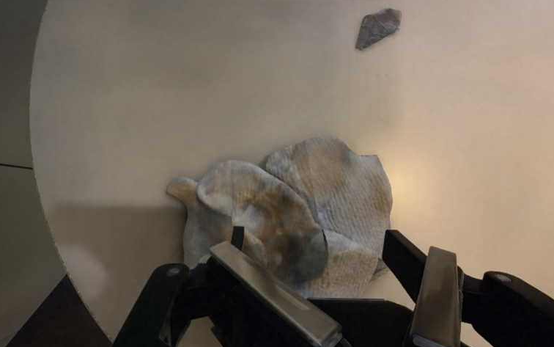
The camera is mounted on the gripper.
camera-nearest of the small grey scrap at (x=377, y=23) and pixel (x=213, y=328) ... pixel (x=213, y=328)
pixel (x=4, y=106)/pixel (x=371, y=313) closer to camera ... pixel (x=371, y=313)
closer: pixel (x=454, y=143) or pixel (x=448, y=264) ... pixel (x=448, y=264)
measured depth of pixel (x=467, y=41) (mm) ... 304
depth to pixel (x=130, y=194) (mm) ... 277
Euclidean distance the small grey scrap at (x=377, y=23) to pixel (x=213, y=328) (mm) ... 362
